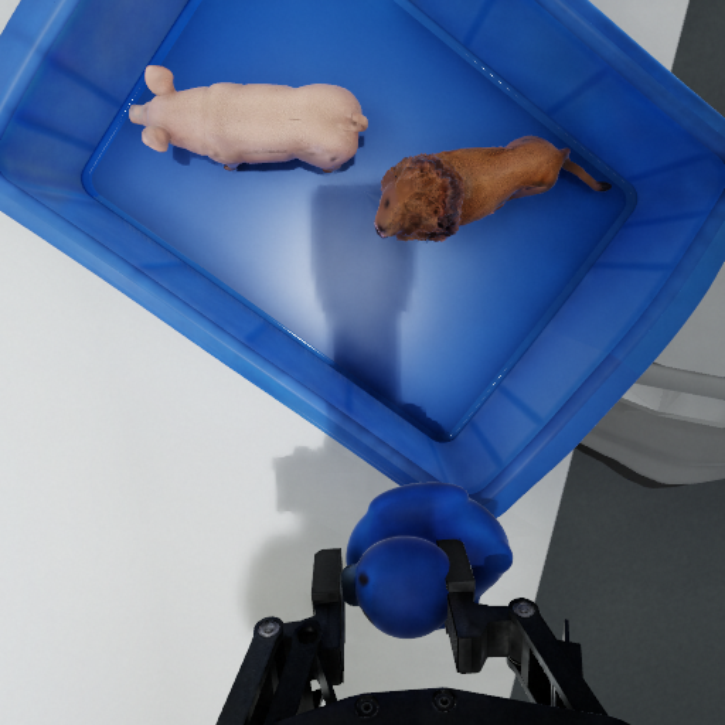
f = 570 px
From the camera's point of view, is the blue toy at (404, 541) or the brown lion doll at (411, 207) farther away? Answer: Between the brown lion doll at (411, 207) and the blue toy at (404, 541), the greater distance from the camera belongs to the brown lion doll.
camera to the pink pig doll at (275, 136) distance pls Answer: From the lens, the pink pig doll at (275, 136) is about 0.22 m away.
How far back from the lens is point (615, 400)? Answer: Point (615, 400) is at a depth of 0.22 m.
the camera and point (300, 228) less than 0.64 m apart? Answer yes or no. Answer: yes
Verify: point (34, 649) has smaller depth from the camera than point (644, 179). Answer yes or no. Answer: no
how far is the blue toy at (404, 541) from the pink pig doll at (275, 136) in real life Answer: The straight-line distance between the pink pig doll at (275, 136) and the blue toy at (404, 541) is 0.16 m.
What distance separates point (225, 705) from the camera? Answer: Relative to the camera, point (225, 705) sits at a depth of 0.12 m.
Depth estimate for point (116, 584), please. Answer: The estimated depth of point (116, 584) from the camera is 0.30 m.
